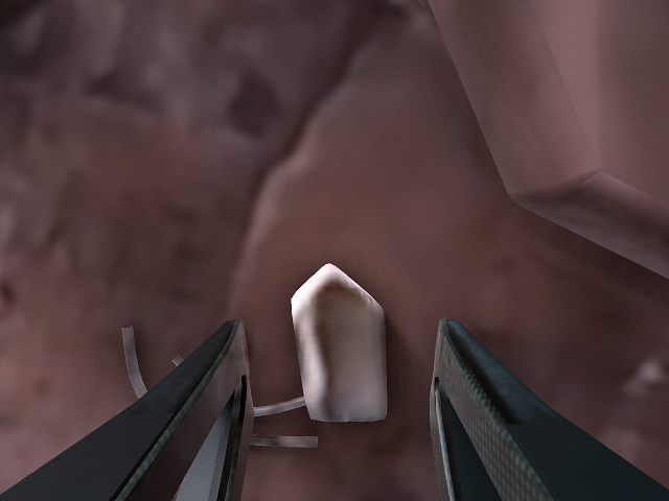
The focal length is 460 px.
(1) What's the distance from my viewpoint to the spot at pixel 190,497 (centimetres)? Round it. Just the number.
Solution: 8
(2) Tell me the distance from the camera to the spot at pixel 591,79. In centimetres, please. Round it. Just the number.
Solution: 3
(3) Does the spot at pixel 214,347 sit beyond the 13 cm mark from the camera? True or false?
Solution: false
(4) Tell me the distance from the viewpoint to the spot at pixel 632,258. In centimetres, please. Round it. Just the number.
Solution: 4
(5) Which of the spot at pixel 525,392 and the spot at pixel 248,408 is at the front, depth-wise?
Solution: spot at pixel 525,392
